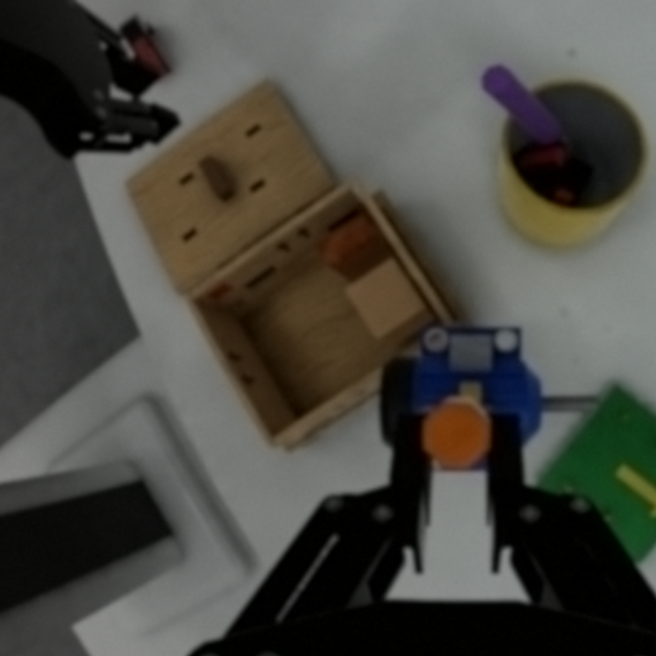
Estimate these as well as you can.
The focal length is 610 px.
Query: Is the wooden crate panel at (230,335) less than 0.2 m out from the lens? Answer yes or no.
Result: No
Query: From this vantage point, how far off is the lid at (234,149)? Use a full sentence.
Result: The scene depth at the lid at (234,149) is 0.394 m.
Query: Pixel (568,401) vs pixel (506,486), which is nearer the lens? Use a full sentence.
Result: Weighing pixel (568,401) against pixel (506,486) for camera distance, the nearer is pixel (506,486).
